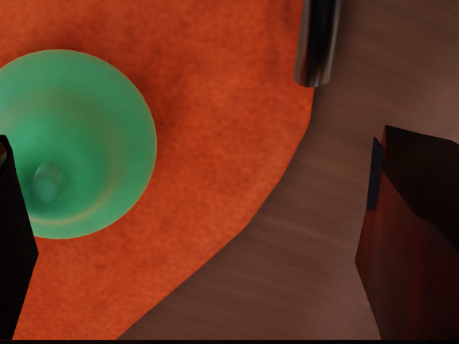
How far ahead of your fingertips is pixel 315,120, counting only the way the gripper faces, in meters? roughly 0.058 m
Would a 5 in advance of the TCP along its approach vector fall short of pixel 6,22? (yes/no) no
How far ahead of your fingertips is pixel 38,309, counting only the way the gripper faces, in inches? roughly 2.3 in
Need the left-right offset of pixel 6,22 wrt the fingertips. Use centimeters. 4.4 cm left
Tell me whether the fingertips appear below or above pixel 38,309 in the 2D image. above
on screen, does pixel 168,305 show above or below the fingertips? below
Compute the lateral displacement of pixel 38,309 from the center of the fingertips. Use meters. 0.047 m left
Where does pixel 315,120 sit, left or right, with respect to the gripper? right
